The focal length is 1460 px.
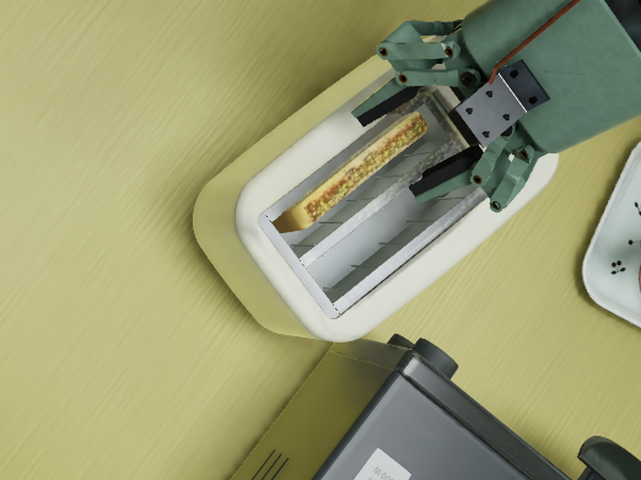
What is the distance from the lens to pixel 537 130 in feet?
2.69

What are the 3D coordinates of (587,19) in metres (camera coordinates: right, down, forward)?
(0.139, -0.115, 0.759)

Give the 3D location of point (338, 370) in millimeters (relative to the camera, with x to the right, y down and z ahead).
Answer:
(13, 93, 1045)

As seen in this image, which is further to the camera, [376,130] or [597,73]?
[376,130]

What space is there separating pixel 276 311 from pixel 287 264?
61 mm

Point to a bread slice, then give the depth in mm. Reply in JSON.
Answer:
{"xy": [386, 144], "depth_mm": 929}

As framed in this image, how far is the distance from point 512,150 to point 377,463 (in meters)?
0.23

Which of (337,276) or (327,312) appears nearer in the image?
(327,312)

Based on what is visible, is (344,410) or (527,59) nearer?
(527,59)

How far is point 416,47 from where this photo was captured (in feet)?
2.76

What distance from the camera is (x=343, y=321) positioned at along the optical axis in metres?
0.96

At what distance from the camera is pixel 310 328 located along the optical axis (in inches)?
37.69

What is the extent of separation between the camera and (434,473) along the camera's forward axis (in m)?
0.94

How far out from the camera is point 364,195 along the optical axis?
1022 mm

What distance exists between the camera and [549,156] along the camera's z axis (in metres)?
1.00

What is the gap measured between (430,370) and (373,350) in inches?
2.85

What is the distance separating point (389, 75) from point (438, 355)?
190 mm

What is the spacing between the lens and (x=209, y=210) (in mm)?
1029
